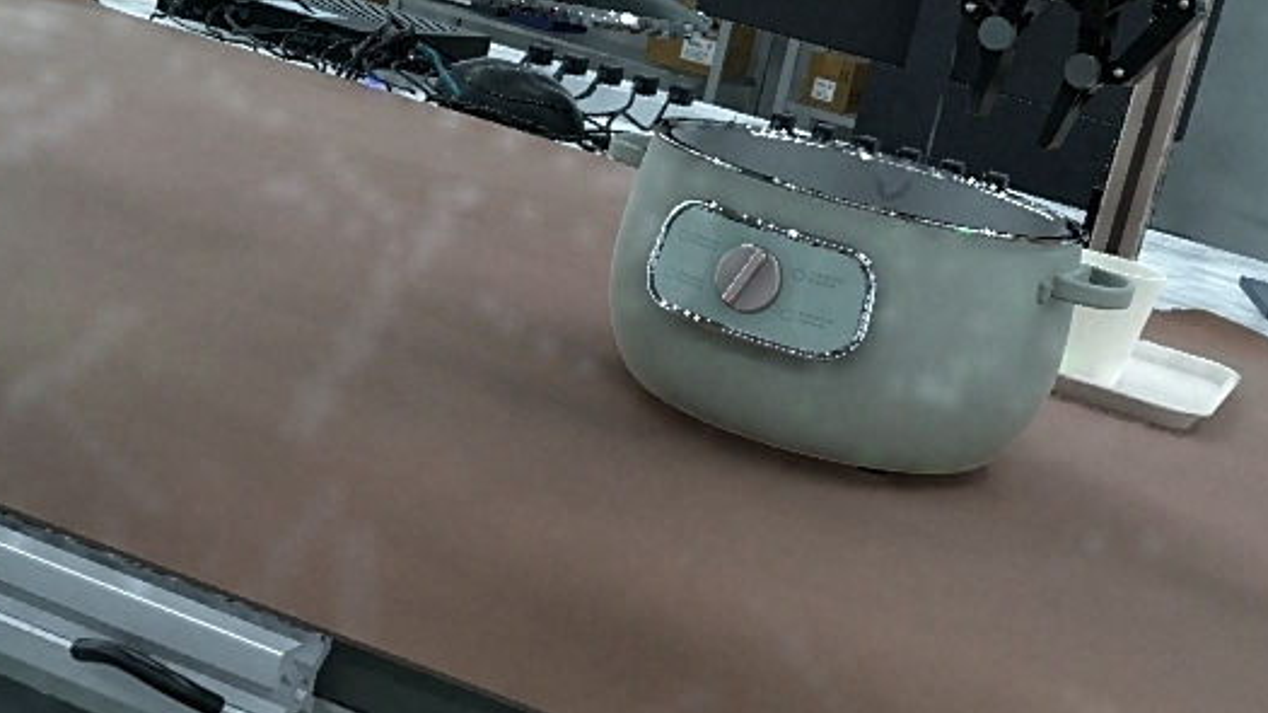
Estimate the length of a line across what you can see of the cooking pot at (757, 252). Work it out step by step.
Real size ~ 24.4 cm
Edge pixels: (616, 241), (1059, 363)
Apparent size = sqrt((1059 - 616)**2 + (363 - 241)**2) = 459 px
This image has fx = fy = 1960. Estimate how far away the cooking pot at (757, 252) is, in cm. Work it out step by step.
Depth = focal length * real size / apparent size = 1960 * 24.4 / 459 = 104.2 cm
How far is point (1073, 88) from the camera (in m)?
1.03
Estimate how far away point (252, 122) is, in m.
1.61
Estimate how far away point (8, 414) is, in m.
0.80
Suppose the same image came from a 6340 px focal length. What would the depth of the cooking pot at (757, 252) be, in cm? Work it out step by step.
Depth = focal length * real size / apparent size = 6340 * 24.4 / 459 = 337.0 cm
